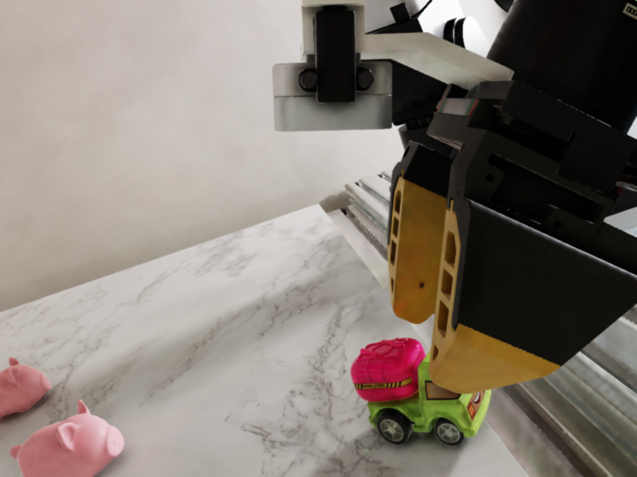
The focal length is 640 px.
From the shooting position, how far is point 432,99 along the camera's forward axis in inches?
16.91

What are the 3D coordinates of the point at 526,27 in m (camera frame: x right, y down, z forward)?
(0.070, -0.071, 0.214)

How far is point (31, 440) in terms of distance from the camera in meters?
0.30

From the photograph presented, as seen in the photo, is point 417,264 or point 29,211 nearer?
point 417,264

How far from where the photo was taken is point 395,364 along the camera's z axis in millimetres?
242

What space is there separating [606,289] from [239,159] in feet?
2.05

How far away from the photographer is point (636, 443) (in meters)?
0.22

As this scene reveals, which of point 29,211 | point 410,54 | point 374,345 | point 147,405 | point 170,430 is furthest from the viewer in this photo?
point 29,211

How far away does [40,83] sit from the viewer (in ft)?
2.38

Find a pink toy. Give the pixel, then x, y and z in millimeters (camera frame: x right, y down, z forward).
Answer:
(91, 453), at (-105, 100, 295)

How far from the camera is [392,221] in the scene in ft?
0.96

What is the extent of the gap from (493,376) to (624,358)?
0.288ft

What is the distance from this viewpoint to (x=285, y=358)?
36.0cm

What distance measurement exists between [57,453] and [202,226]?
508mm

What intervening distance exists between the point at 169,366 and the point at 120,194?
41.4 centimetres

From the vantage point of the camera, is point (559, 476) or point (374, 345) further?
point (374, 345)

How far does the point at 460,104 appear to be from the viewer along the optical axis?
218mm

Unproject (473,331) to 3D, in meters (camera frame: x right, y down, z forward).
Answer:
(0.046, 0.028, 0.188)
